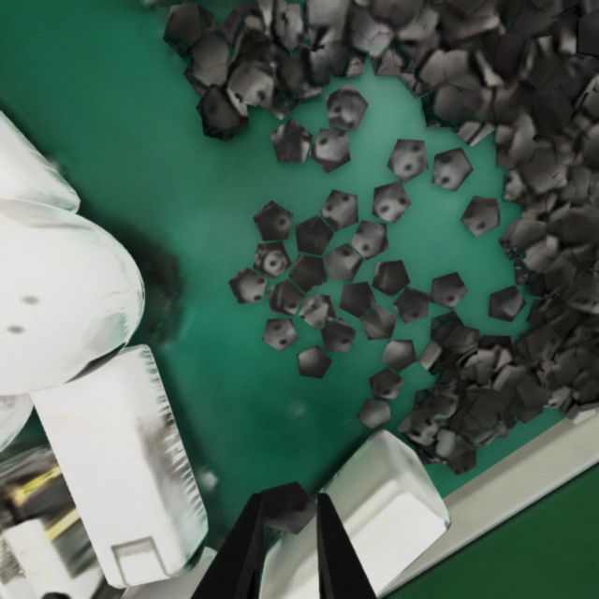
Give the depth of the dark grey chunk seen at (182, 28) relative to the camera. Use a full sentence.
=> The dark grey chunk seen at (182, 28) sits 3.8 in from the camera.
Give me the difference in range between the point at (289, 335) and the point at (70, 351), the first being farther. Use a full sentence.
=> Along the optical axis, the point at (289, 335) is offset behind the point at (70, 351) by 1.9 in.
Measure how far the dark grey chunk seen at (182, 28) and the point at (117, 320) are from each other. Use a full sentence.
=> A straight line from the dark grey chunk seen at (182, 28) to the point at (117, 320) would be 4.5 in long.
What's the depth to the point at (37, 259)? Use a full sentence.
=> From where the picture was taken, the point at (37, 259) is about 2.6 in away.
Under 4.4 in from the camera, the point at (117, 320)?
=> yes
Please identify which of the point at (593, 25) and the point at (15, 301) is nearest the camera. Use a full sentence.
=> Comparing the point at (593, 25) and the point at (15, 301), the smaller distance from the camera belongs to the point at (15, 301).
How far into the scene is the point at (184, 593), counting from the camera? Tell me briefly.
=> The scene depth at the point at (184, 593) is 4.4 in.
